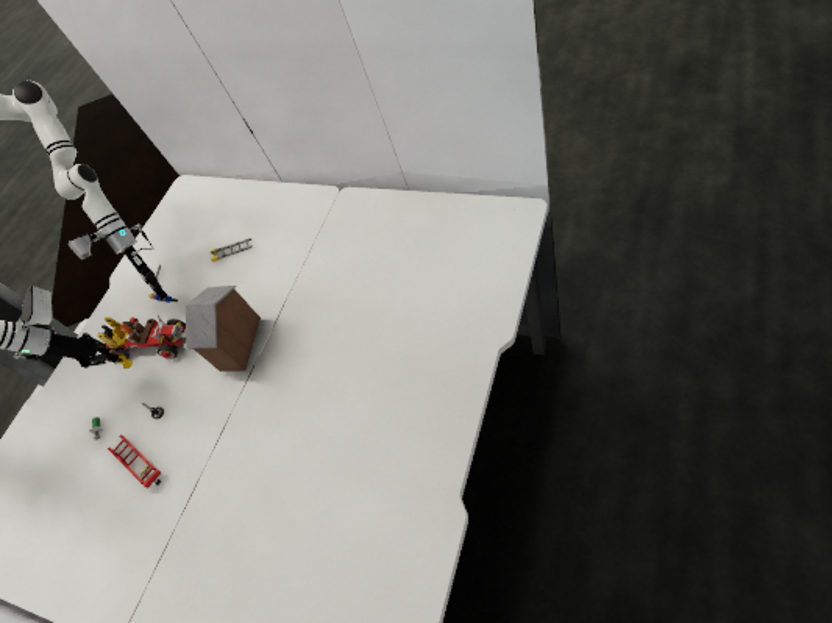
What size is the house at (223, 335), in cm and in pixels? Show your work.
Physical span ≈ 20.6 cm
Endpoints: (223, 286), (223, 371)
Span in the image = 371 − 286 = 85 px
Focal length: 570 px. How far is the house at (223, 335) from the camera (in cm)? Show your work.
Depth = focal length × physical span ÷ span in the image = 570 × 20.6 ÷ 85 = 138.1 cm
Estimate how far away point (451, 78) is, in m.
1.232
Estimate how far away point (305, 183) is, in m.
1.697
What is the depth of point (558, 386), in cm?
197.1
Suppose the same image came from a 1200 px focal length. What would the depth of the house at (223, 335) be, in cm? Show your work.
Depth = focal length × physical span ÷ span in the image = 1200 × 20.6 ÷ 85 = 290.8 cm
